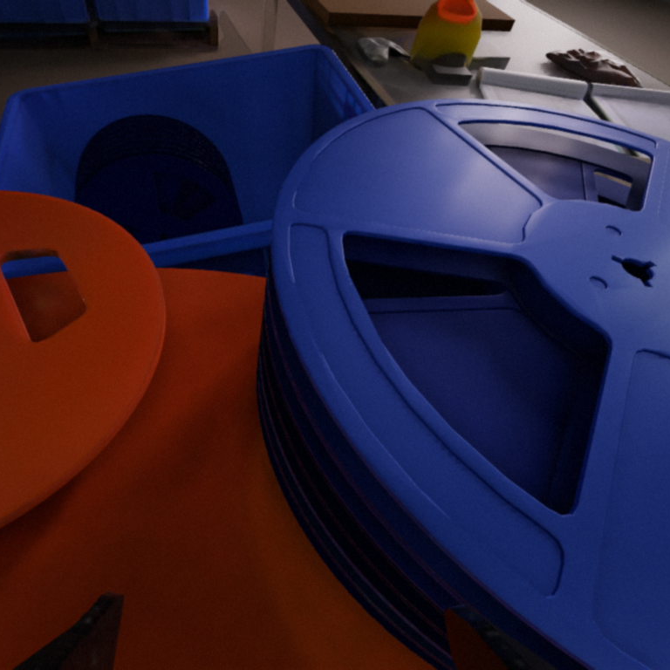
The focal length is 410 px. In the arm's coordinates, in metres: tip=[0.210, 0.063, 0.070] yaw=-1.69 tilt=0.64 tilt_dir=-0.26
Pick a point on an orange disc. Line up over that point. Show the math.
Orange disc: at (27, 394)
Spot straight below the gripper: (248, 628)
Offset right in the picture ≈ -0.133 m
Offset up in the picture ≈ 0.107 m
Picture right, in the arm's axes = (cos(yaw), sin(yaw)) = (cos(-1.69), sin(-1.69)) = (-0.119, -0.993)
Picture up, in the arm's axes = (-sin(yaw), cos(yaw)) = (0.993, -0.119)
Move = offset right * picture right + offset up * picture up = -0.133 * (-0.119, -0.993) + 0.107 * (0.993, -0.119) = (0.122, 0.119) m
New position = tip + move = (0.210, 0.063) + (0.122, 0.119) = (0.332, 0.182) m
Distance to move = sqrt(0.122^2 + 0.119^2) = 0.170 m
Lined up before moving (within 0.02 m)? 0.170 >= 0.02, so no
